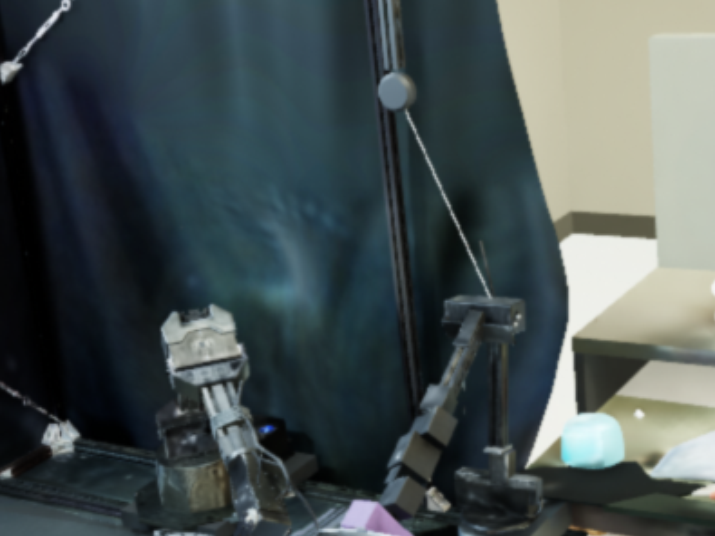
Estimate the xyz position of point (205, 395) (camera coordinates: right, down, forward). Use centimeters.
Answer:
(-19.4, 16.3, 183.8)

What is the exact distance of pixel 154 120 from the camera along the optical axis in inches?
88.39

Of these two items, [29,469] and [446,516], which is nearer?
[446,516]

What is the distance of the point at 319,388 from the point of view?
226.7 cm

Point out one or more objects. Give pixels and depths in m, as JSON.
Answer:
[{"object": "turquoise rounded block", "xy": [580, 439], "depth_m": 2.102}, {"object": "dark flat slab", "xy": [661, 502], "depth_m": 1.963}]

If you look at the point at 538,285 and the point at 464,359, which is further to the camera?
the point at 538,285

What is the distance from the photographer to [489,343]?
188.2 cm

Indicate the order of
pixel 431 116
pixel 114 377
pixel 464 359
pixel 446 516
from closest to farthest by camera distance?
pixel 464 359, pixel 431 116, pixel 446 516, pixel 114 377

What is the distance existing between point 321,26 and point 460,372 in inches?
22.08

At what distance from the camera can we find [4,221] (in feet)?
7.985

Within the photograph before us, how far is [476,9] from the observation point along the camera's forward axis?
6.295ft

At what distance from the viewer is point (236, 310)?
2.360 metres

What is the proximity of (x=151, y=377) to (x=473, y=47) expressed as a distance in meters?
0.857

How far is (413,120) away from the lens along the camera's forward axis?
2.016m

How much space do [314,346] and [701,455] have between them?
61.1 centimetres

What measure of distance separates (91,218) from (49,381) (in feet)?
1.095

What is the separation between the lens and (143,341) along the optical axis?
2406mm

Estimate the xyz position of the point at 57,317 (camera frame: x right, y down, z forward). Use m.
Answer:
(-0.520, 0.086, 2.499)
